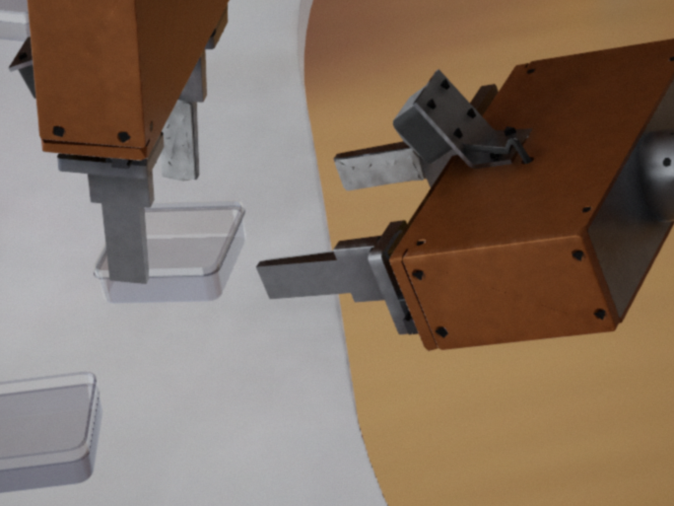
The direct distance between the empty clear small box at (10, 422) and point (345, 177) works out to 19.5 centimetres.
The direct distance between point (613, 326) and point (548, 148) works out to 9.2 centimetres.
The direct distance between point (670, 138) and point (418, 270) works out to 11.1 centimetres.
The direct distance between point (322, 278) and point (184, 39) works out to 11.3 centimetres.
